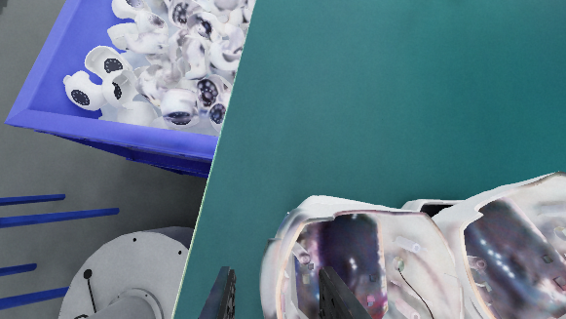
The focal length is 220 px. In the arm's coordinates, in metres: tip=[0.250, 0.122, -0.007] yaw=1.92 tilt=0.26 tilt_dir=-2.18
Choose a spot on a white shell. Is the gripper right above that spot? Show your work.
White shell: at (196, 49)
Going straight down, the gripper lands at: (278, 287)
Gap right in the image ≈ -0.159 m
Gap up in the image ≈ 0.326 m
Image right, in the arm's axes = (cos(yaw), sin(yaw)) = (cos(1.92), sin(1.92)) = (-0.342, 0.940)
Image up, in the arm's axes = (-sin(yaw), cos(yaw)) = (-0.940, -0.342)
Move = gap right × image right + gap up × image up = -0.159 × (-0.342, 0.940) + 0.326 × (-0.940, -0.342) = (-0.252, -0.261) m
Target = tip + move = (0.250, 0.122) + (-0.252, -0.261) = (-0.002, -0.139) m
Distance to move = √((-0.252)² + (-0.261)²) = 0.363 m
Lined up (within 0.02 m)? 0.363 ≥ 0.02, so no
